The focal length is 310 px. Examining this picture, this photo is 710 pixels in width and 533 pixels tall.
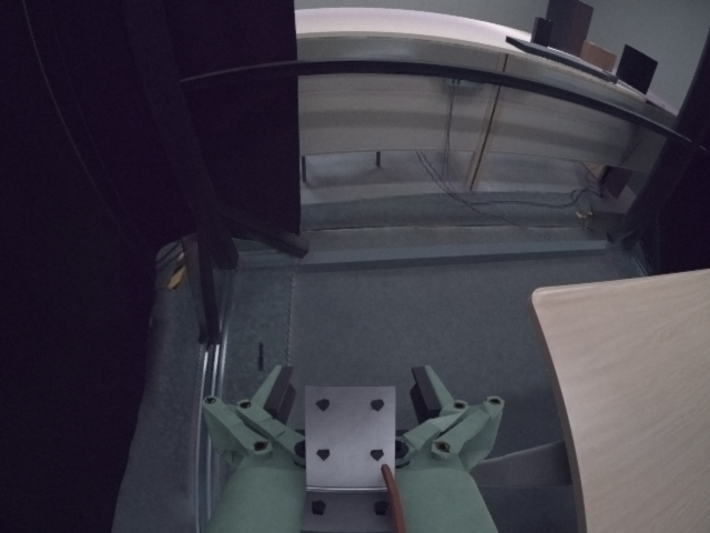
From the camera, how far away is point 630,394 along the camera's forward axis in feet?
0.798

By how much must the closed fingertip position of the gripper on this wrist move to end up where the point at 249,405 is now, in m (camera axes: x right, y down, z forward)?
(-0.050, -0.006, -0.072)

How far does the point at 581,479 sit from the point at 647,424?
0.129 metres

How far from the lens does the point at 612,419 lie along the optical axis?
9.05 inches

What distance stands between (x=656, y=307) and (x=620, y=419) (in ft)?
0.730

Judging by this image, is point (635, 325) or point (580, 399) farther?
point (635, 325)

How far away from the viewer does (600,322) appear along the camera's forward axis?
308 mm

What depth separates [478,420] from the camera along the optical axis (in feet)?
0.398

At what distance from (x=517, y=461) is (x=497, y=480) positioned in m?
0.102

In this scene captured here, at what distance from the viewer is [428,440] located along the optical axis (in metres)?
0.112

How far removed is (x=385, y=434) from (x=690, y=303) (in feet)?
2.120

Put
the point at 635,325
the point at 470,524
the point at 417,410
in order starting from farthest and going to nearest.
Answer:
the point at 635,325 → the point at 417,410 → the point at 470,524

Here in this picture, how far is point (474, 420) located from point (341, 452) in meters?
0.073

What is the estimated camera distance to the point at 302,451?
0.103 meters

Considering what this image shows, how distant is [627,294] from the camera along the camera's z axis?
1.092 feet

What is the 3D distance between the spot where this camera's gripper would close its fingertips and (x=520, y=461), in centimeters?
38.9

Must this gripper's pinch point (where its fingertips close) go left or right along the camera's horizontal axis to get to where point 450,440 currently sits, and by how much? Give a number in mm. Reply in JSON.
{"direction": "right", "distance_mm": 41}

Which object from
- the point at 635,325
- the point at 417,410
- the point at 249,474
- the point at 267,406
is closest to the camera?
the point at 249,474

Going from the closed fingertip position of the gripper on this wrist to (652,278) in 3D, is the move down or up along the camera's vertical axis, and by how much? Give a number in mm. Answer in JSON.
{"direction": "up", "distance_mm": 54}

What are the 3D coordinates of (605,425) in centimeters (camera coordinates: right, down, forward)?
(27.6, 17.6, 22.7)

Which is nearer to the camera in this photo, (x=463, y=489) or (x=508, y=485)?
(x=463, y=489)

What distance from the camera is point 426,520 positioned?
0.219ft

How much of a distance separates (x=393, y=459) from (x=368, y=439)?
10 mm

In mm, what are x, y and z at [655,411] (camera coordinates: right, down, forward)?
(378, 182, 223)

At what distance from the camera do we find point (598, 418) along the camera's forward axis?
23.4 cm

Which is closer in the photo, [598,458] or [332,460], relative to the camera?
[332,460]

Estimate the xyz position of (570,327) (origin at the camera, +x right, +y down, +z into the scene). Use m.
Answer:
(0.263, 0.074, 0.307)
